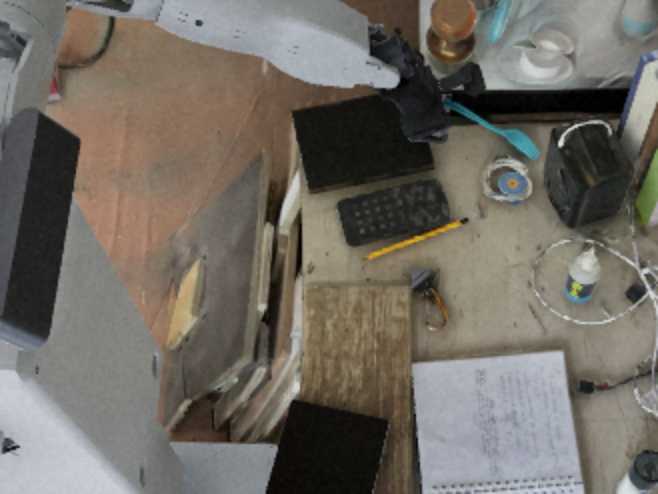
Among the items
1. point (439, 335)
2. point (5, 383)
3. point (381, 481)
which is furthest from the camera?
point (439, 335)

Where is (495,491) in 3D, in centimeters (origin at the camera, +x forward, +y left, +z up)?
(149.8, -22.8, -33.5)

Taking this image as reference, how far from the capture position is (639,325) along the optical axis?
5.257 feet

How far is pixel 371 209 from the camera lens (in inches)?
66.99

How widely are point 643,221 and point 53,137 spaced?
43.12 inches

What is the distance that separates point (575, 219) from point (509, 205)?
4.33 inches

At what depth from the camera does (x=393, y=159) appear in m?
1.734

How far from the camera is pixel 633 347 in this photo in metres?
1.588

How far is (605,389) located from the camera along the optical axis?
1.556 meters

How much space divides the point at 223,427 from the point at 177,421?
0.116m

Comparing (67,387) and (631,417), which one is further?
(631,417)

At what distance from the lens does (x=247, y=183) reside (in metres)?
2.252

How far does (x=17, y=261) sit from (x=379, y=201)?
3.236ft

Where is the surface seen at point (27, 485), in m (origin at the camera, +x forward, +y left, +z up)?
(1.127, 0.303, -0.239)

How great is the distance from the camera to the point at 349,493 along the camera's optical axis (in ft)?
4.892

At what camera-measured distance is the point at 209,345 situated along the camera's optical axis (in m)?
2.338
